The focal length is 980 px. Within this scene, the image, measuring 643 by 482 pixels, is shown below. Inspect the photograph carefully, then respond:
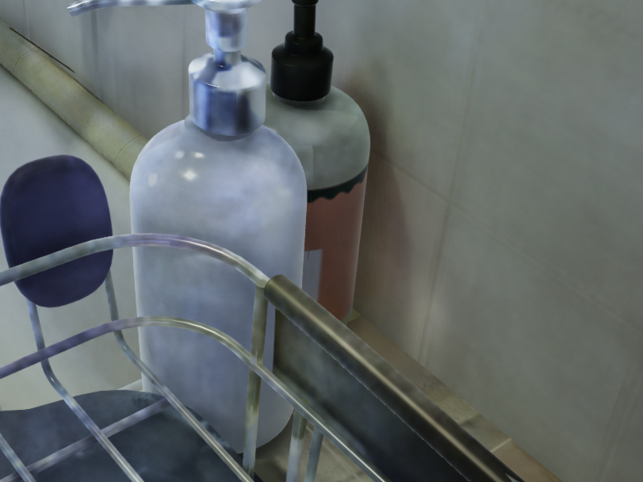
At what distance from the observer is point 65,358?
2.310 ft

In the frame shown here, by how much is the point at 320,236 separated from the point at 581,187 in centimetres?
12.3

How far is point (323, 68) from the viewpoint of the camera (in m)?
0.42

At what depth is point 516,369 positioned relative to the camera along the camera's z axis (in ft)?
1.42

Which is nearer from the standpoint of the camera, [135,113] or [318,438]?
[318,438]

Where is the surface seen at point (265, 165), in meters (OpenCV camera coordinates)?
(-0.021, -0.028, 0.365)

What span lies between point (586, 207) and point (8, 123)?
50.6 centimetres

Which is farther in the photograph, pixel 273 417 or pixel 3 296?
pixel 3 296

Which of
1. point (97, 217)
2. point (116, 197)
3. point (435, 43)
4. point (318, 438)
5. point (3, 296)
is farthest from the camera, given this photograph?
point (3, 296)

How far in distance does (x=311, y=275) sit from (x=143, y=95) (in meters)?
0.24

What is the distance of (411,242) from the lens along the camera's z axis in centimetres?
46.5

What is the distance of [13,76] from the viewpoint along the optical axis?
740 millimetres

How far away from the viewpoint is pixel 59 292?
1.204 feet

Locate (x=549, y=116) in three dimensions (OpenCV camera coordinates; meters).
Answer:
(0.087, -0.048, 0.374)

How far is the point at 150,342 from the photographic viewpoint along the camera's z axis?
1.331 ft

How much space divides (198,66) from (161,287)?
0.283 feet

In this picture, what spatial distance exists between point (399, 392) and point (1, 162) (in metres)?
0.55

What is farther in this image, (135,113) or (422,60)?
(135,113)

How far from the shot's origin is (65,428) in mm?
404

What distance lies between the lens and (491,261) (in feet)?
1.39

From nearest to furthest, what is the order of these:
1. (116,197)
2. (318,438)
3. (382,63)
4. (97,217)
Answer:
(318,438)
(97,217)
(382,63)
(116,197)

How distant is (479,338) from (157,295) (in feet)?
0.50

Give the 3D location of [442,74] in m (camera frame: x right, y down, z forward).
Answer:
(0.051, -0.070, 0.413)
